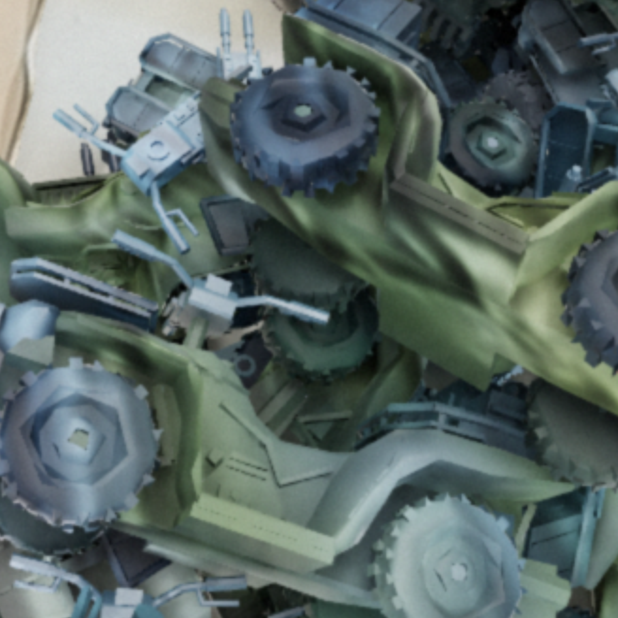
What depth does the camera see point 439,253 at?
Approx. 0.278 m

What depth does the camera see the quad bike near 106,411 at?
Approx. 0.255 m

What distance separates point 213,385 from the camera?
Approx. 0.295 m

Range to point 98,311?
Approx. 0.280 m

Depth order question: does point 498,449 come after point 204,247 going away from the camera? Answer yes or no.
No

